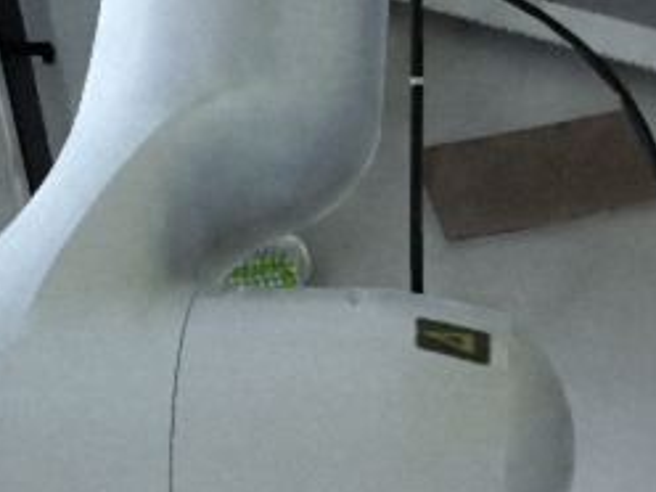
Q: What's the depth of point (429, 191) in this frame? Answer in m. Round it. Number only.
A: 1.5
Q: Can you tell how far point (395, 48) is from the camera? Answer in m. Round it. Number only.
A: 1.7
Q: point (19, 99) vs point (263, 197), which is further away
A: point (19, 99)
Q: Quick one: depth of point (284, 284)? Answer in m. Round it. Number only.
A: 1.4
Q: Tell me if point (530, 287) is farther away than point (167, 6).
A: yep
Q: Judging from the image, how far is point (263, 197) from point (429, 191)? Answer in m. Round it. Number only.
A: 0.8
